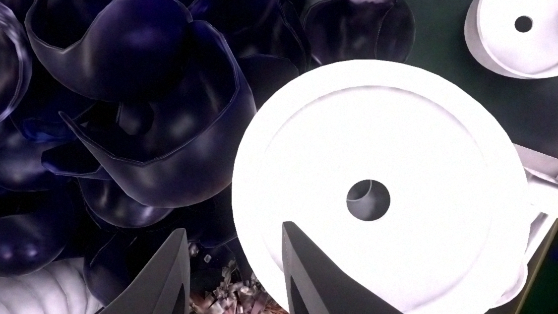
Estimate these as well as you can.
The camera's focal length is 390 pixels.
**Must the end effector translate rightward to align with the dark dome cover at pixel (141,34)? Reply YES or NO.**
NO.

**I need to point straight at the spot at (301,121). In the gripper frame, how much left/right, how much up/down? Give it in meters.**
right 0.027, up 0.017

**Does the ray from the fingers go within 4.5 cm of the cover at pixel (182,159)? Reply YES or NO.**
YES.

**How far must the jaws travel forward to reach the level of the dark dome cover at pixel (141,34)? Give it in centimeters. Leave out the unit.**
13.4

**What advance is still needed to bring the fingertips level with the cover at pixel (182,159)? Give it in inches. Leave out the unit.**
2.9

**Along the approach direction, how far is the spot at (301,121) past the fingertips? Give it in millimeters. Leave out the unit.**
44

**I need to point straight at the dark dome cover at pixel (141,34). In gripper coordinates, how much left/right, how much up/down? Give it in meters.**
left 0.046, up 0.028

